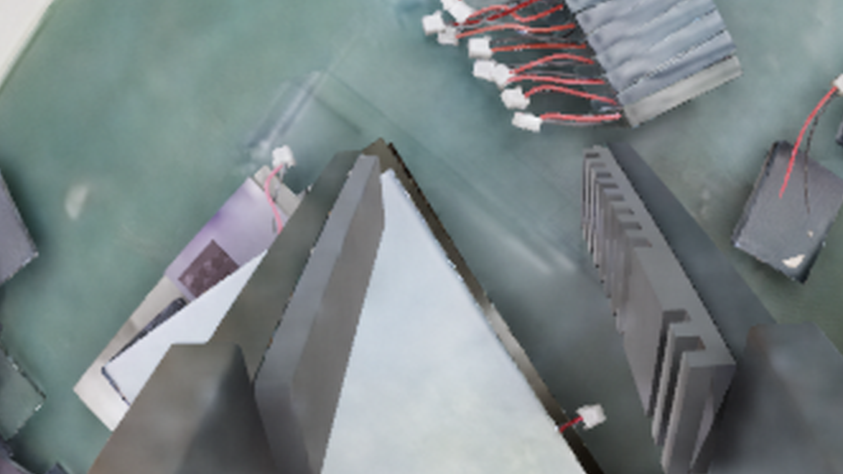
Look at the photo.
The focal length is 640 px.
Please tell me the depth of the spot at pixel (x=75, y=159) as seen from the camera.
About 0.149m.

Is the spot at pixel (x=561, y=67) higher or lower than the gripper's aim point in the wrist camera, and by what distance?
0.006m up.

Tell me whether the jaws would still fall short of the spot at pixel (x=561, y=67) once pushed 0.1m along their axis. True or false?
False.

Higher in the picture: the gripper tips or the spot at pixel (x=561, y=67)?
The spot at pixel (x=561, y=67).

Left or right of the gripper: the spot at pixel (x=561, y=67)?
Right.

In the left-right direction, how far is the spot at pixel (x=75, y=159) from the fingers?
0.108m to the left.

